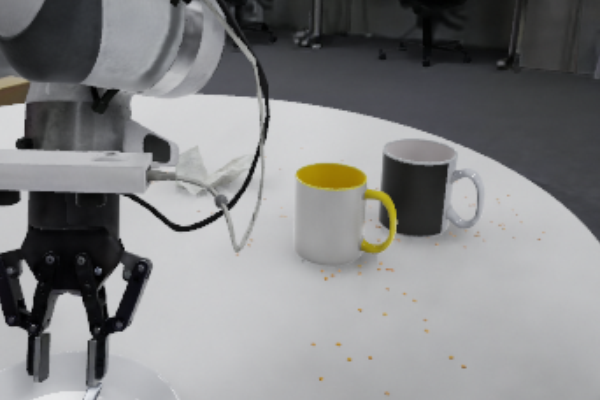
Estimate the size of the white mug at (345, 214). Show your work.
True span ≈ 11.2 cm
Opposite edges: (295, 214), (396, 214)
Span in pixels = 396 - 295 = 101 px
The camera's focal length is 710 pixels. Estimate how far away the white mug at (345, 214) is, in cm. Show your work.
Distance = focal length · true span / span in pixels = 710 · 11.2 / 101 = 78.7 cm
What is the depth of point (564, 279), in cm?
78.3
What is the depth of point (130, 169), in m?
0.488
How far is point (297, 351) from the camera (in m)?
0.669
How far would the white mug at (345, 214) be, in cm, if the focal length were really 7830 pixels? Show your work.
Distance = focal length · true span / span in pixels = 7830 · 11.2 / 101 = 868.3 cm
